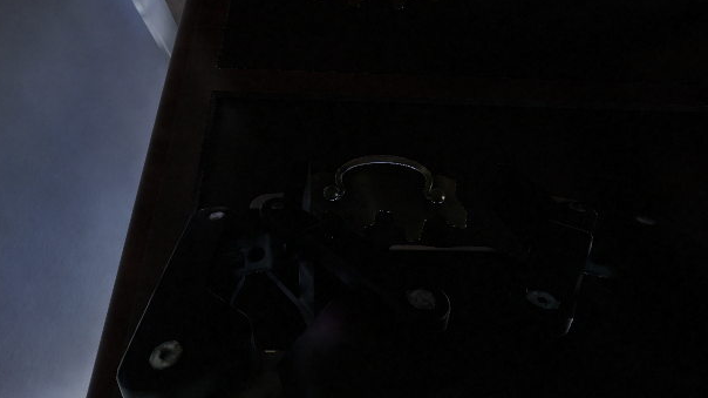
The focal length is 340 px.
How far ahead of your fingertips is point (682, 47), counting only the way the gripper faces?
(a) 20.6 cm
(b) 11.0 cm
b
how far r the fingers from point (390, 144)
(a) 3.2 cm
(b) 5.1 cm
b
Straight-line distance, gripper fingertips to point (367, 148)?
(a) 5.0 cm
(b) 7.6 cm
a
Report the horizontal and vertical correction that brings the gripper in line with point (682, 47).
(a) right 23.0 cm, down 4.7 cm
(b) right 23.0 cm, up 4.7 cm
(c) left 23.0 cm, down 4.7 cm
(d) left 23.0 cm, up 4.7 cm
b
